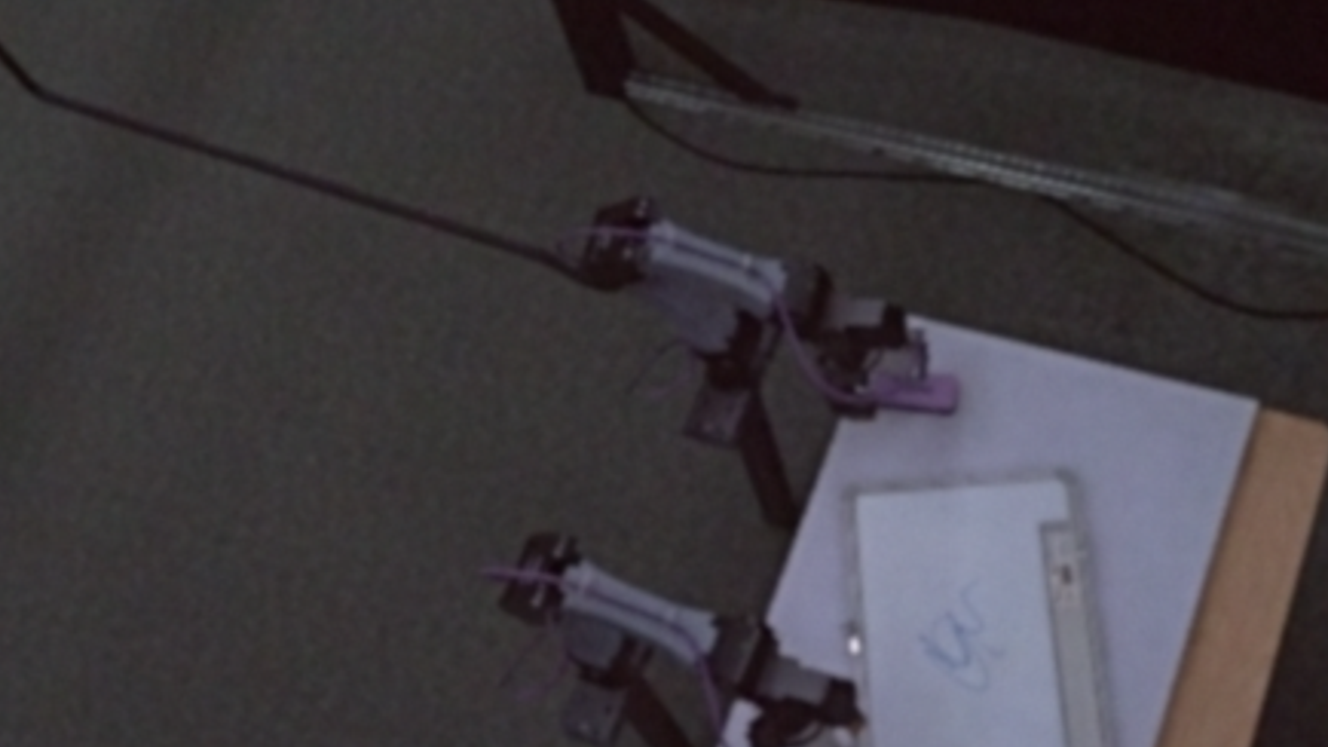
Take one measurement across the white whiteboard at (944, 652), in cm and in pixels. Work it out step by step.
Actual size ≈ 30.0 cm
Edges: (854, 661), (1098, 639)
Size in pixels = √((1098 − 854)² + (661 − 639)²) = 245 px
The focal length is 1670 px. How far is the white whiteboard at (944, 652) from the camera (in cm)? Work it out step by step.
Depth = focal length × actual size / size in pixels = 1670 × 30.0 / 245 = 204.5 cm
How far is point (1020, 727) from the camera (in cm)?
209.0
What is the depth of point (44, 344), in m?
3.538
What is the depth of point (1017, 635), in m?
2.135
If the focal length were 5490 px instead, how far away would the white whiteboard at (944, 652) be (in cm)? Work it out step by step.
Depth = focal length × actual size / size in pixels = 5490 × 30.0 / 245 = 672.2 cm
